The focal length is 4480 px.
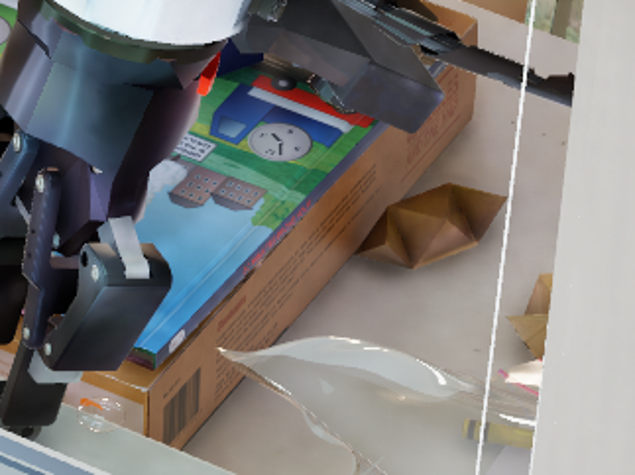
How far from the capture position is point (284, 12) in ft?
5.187

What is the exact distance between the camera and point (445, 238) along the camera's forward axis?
1.886m

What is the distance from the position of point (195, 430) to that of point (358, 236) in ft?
0.462

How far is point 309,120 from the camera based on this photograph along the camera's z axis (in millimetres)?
1860

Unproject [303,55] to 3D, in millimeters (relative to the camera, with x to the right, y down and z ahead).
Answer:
(-5, -64, 1572)

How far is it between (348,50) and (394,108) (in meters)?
0.029

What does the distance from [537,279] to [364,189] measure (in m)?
0.083

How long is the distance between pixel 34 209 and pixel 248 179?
9.22 inches

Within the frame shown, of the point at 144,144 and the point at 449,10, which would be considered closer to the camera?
the point at 144,144

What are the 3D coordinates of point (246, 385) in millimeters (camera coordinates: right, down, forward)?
(-29, 60, 1821)

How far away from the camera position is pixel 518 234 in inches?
75.21

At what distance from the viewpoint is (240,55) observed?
1882mm

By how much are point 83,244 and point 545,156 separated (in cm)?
39.8

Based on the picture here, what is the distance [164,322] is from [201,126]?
0.130 meters

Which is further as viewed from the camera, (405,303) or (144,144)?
(405,303)

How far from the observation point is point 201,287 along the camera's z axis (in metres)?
1.768

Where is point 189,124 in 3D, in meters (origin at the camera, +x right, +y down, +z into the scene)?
(-0.046, -0.040, 1.598)

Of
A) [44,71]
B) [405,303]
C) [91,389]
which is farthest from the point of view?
[405,303]

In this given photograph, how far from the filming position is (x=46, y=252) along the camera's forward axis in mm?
1602

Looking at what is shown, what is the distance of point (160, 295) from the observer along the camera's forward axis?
1576 millimetres

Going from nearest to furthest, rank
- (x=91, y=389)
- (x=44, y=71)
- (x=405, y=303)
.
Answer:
(x=44, y=71) → (x=91, y=389) → (x=405, y=303)

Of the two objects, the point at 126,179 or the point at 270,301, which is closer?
the point at 126,179

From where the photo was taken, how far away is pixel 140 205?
1.586 m
